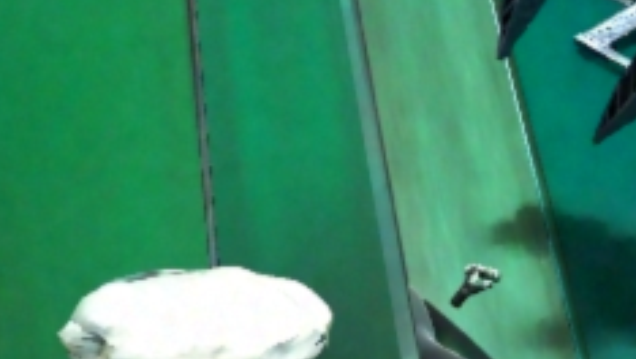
From the lens, the spot at pixel (42, 175) is about 1.49 m away.
Measured in 3D, the distance from the spot at pixel (254, 243) to the spot at pixel (583, 308) is 0.20 m.
Along the camera's viewing axis, the spot at pixel (452, 246) is 1.58 m out.
From the lens, the spot at pixel (583, 308) is about 1.52 m away.
The distance from the camera to the spot at pixel (419, 85) is 1.72 m.
The z-distance from the camera to the spot at pixel (20, 85) is 1.57 m.
The camera sees the spot at pixel (229, 237) at a depth of 1.44 m.
Measured point to point, the spot at pixel (419, 85) and the spot at pixel (20, 85) are 0.27 m apart.
